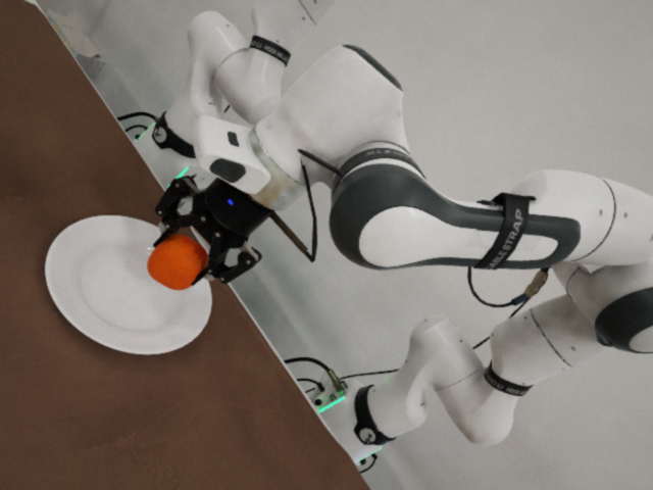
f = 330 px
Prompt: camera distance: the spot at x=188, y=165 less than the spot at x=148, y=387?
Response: No.

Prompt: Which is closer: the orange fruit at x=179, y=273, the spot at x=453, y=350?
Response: The orange fruit at x=179, y=273.

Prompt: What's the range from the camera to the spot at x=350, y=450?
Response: Approximately 72.5 centimeters.

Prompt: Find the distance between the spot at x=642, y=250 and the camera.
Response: Approximately 37.9 centimeters.

